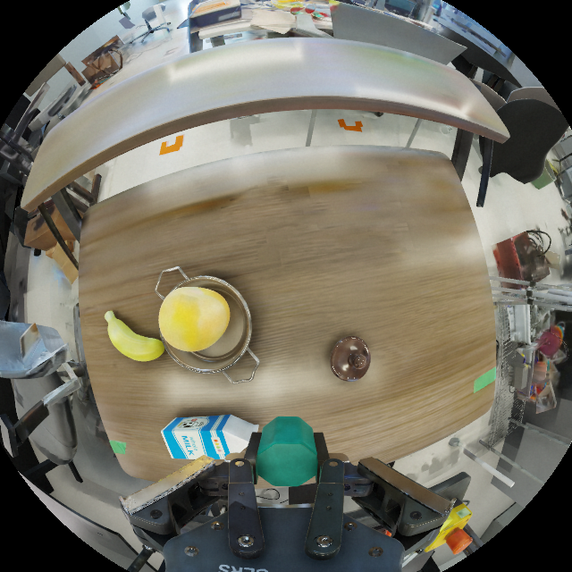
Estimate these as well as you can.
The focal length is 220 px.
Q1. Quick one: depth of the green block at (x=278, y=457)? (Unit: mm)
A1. The depth is 106 mm.

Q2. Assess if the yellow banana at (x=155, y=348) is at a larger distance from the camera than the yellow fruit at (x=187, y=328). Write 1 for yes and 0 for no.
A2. 1

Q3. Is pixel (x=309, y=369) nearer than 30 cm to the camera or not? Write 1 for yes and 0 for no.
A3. 1

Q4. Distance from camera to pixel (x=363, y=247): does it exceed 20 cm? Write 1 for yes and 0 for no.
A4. 1

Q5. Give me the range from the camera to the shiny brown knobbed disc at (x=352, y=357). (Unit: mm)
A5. Estimated at 215 mm.

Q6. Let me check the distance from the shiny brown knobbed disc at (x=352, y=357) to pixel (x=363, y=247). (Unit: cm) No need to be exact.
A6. 12 cm or so.

